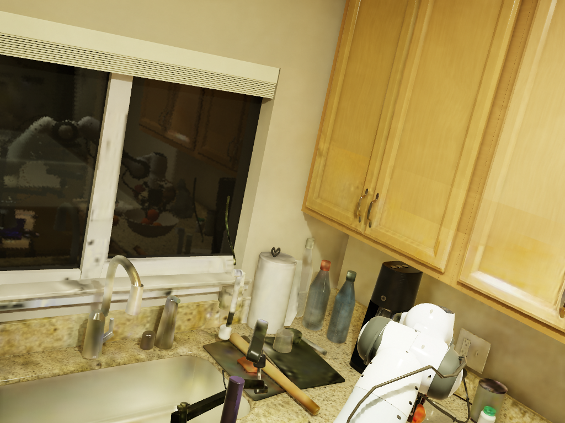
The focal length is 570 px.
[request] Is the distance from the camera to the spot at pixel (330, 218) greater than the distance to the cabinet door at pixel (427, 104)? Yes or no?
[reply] Yes.
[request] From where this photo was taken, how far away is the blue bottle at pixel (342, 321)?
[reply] 226 cm.
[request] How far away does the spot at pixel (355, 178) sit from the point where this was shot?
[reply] 208 cm.
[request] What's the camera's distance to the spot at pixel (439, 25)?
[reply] 179 cm.
